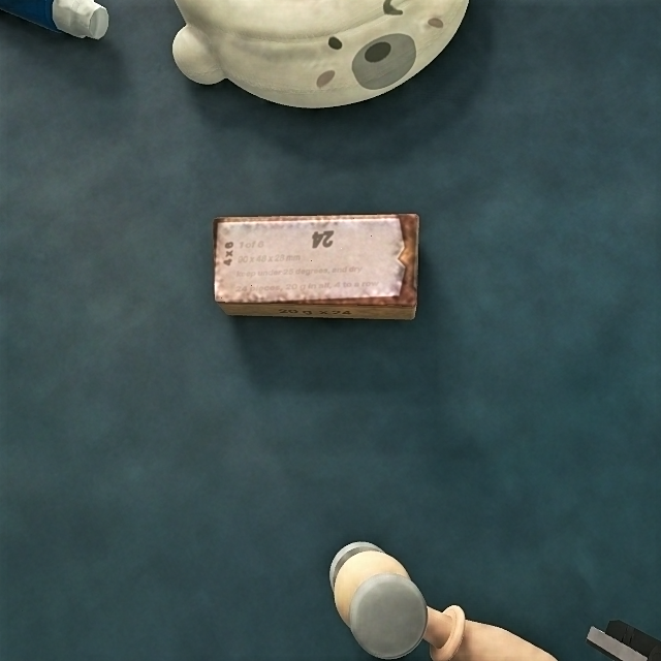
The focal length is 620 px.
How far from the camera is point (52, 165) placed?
414 mm

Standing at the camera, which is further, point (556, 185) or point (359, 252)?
point (556, 185)

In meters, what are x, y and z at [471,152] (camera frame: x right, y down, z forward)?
(0.089, -0.112, 0.391)

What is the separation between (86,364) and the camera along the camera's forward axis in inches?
14.77

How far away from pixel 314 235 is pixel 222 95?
5.40 inches

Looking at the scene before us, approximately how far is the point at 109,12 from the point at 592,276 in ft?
1.234

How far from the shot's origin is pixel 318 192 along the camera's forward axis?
0.392 meters

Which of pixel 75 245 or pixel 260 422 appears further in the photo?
pixel 75 245

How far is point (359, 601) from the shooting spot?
0.838 ft

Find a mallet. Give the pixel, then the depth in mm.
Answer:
[354, 576], 279 mm

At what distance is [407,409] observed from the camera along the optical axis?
352 mm

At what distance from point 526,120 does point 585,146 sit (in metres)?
0.040

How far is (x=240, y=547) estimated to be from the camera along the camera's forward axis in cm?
33.9

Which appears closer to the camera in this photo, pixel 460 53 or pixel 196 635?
pixel 196 635

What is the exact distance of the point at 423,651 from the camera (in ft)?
1.044

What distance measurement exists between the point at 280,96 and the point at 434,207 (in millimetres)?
120

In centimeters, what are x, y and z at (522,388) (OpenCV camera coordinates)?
(10.8, 3.3, 34.9)

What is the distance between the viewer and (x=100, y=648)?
332mm
